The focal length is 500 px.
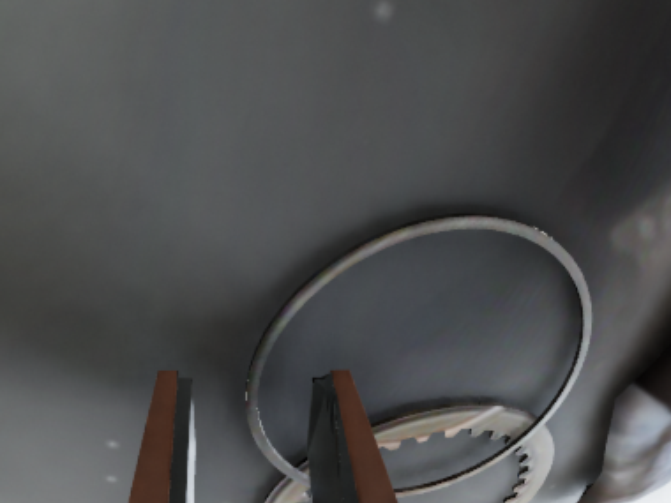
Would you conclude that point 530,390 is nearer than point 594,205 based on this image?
No

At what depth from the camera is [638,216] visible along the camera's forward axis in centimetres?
11.7

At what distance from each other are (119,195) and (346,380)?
0.060 m

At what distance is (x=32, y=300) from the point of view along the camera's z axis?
0.312ft

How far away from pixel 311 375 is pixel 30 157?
0.081 meters

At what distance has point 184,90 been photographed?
0.268ft

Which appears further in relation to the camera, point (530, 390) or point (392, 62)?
point (530, 390)

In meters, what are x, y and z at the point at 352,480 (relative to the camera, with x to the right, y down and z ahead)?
(0.004, 0.040, 0.083)

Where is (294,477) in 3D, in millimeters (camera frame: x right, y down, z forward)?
(-10, 65, 135)

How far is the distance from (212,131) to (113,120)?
0.018m

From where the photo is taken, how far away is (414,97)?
9.1 cm

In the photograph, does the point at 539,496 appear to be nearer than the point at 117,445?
No

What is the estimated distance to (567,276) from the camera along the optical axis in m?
0.122

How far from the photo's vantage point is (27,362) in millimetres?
103

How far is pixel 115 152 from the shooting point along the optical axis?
0.084m

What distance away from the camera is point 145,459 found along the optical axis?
3.08 inches

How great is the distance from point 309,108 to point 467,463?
0.128m
